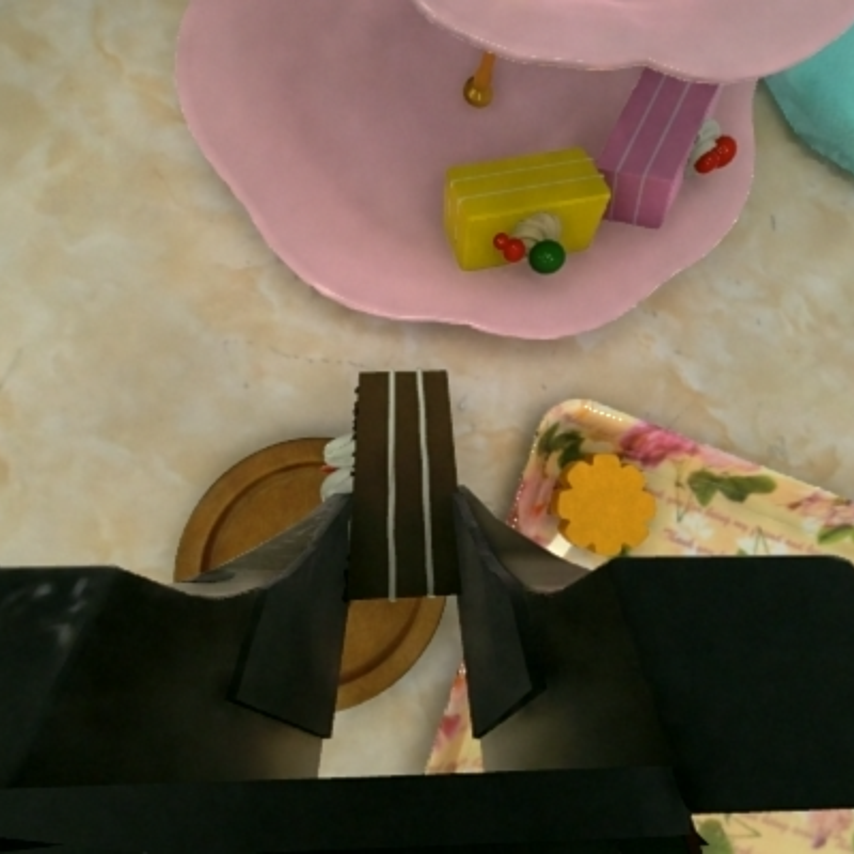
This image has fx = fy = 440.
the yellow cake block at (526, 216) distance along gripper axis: 3.8 inches
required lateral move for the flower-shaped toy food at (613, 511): right
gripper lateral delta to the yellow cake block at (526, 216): right: 2.0 inches
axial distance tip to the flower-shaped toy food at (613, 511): 0.6 inches
